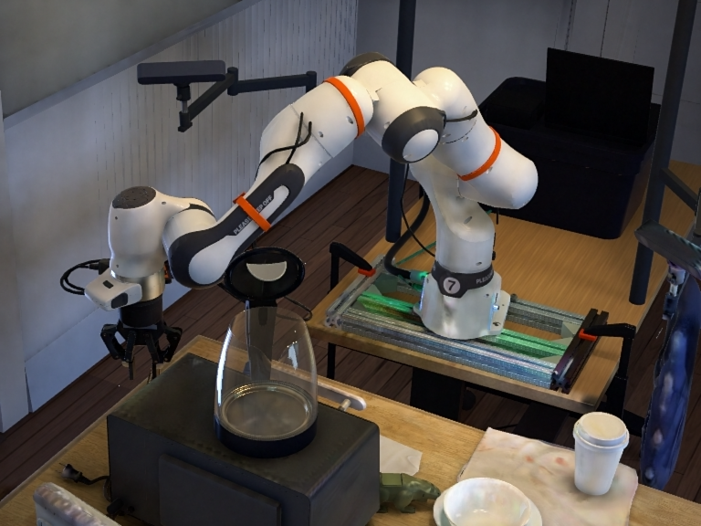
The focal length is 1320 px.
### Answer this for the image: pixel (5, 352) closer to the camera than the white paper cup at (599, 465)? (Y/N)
N

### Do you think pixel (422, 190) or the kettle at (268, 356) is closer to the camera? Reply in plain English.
It looks like the kettle at (268, 356) is nearer.

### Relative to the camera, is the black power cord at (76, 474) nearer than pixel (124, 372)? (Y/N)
Y

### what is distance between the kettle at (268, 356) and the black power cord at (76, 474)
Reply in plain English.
The distance is about 0.41 m.

